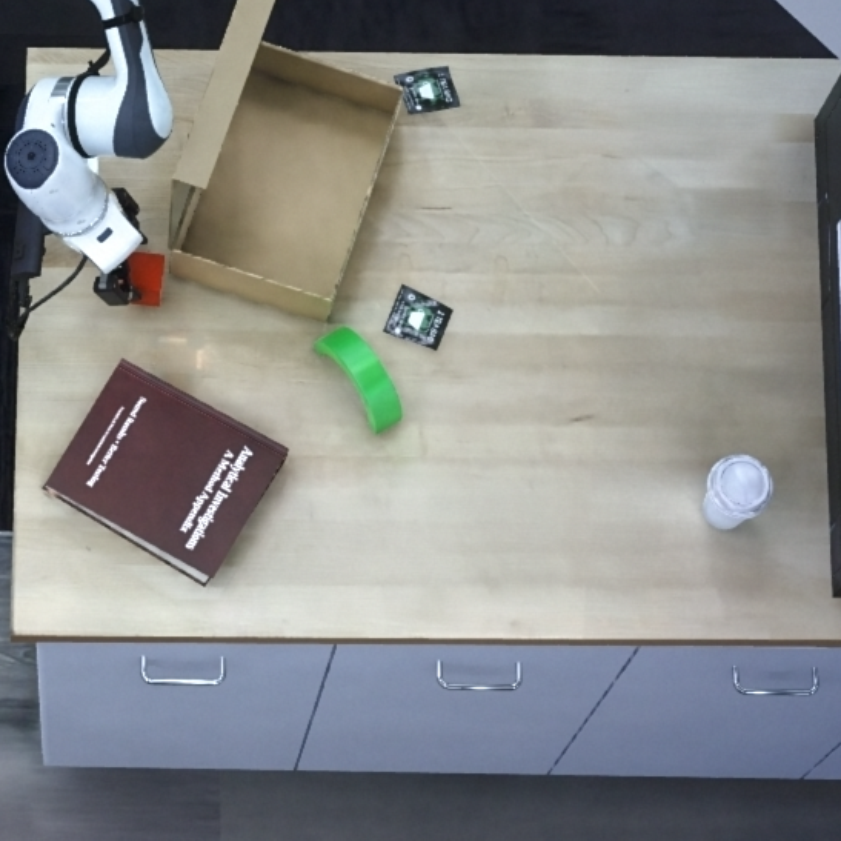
**What does the dark red book measure across? Report lengths in feet.**
0.8 ft

